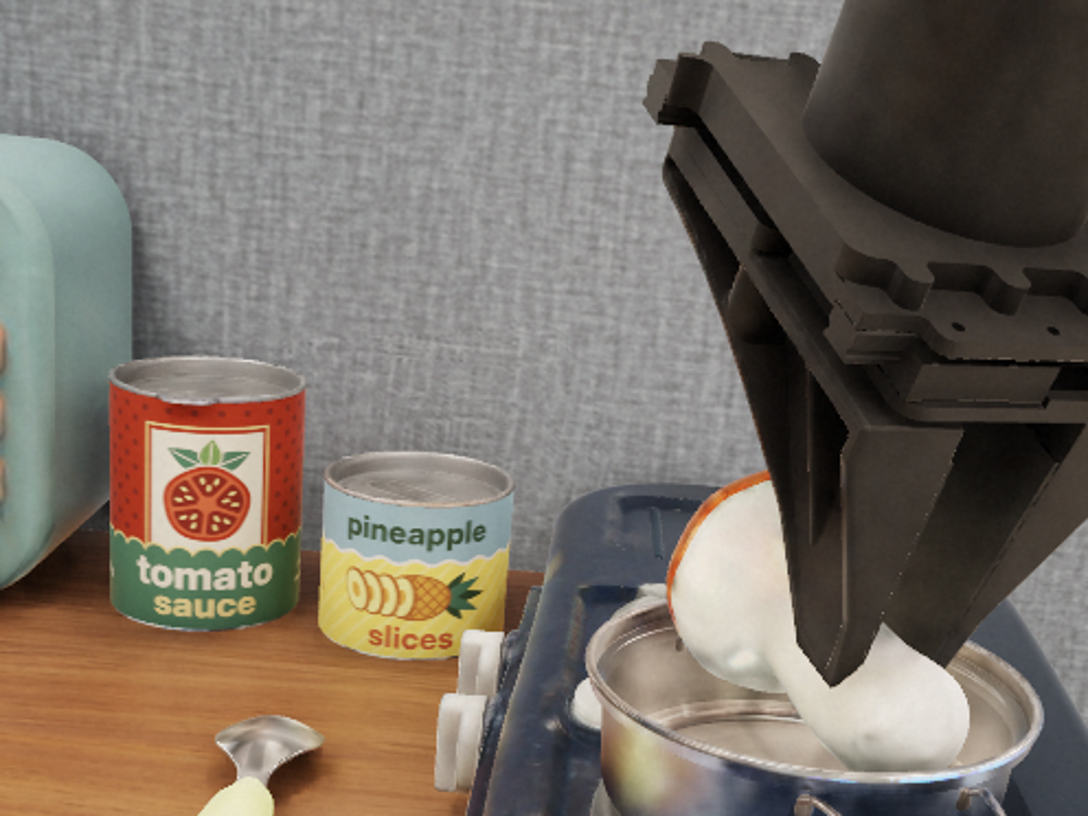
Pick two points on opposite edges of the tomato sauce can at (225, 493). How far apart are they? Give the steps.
True span ≈ 6.4 cm
Edges: (109, 493), (302, 493)
Apparent span = 302 − 109 = 193 px
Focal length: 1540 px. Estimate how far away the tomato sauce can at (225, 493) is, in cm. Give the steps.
Distance = focal length × true span ÷ apparent span = 1540 × 6.4 ÷ 193 = 51.1 cm
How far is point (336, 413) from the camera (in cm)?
61.9
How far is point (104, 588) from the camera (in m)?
0.562
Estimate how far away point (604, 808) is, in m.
0.338
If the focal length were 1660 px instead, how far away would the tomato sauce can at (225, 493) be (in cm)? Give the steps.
Distance = focal length × true span ÷ apparent span = 1660 × 6.4 ÷ 193 = 55.0 cm
